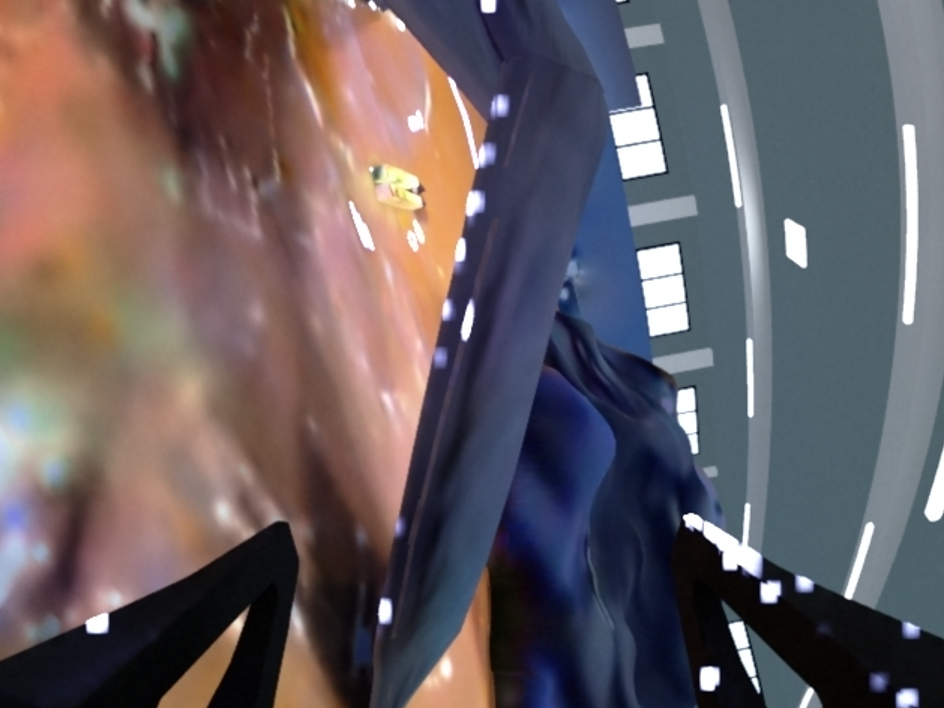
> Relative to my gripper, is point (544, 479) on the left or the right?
right
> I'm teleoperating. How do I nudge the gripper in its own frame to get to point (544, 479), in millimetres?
49 to the right; 182 down; 266 forward
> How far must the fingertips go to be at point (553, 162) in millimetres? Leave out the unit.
94
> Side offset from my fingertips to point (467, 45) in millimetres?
4 to the left
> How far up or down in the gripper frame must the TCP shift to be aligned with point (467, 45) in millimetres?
112 up
